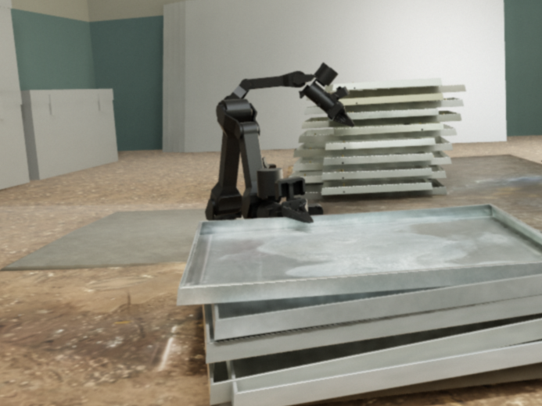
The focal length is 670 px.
[INFO] sensor-to-pale slab at (348,101) distance (meters): 2.50
[INFO] camera-to-silver metal tray at (449,248) distance (meters): 1.16
[INFO] the point at (246,400) range from camera (meters): 0.85
[INFO] lens-to-point at (445,159) distance (meters): 2.53
